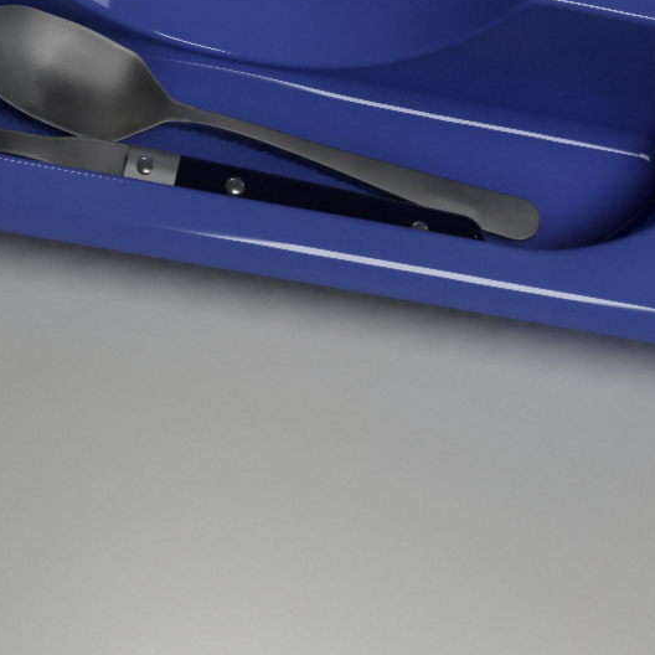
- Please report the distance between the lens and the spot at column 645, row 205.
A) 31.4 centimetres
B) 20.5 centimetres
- A
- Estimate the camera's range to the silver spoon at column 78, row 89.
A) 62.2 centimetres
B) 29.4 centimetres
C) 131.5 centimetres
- B
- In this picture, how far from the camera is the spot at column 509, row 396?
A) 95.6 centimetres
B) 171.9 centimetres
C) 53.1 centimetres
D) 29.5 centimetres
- D
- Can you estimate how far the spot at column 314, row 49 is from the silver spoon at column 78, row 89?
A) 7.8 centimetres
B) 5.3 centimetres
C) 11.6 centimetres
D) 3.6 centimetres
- B
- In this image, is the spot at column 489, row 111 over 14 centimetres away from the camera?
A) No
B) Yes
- B
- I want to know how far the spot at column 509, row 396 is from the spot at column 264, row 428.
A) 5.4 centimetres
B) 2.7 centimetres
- A
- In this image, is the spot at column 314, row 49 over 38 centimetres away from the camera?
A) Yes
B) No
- B
